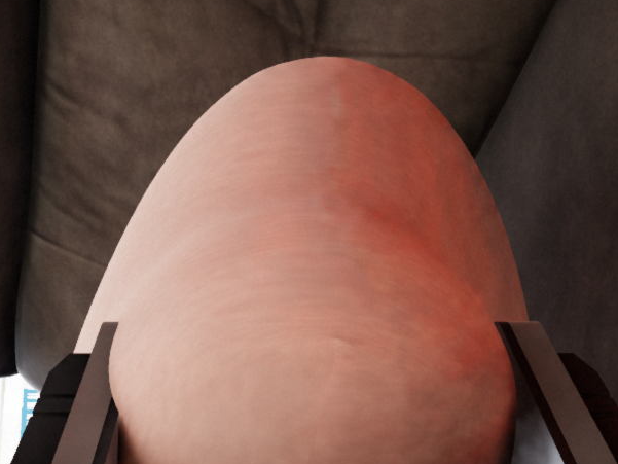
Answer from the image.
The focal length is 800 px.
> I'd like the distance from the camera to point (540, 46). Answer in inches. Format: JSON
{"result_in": 18.9}
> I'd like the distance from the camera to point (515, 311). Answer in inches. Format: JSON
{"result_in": 9.0}
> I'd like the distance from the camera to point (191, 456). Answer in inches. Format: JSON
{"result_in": 3.8}
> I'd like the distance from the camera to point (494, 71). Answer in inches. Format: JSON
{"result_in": 19.7}
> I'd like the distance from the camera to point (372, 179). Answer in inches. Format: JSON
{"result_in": 7.1}
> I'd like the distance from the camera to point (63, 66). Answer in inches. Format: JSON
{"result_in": 22.3}
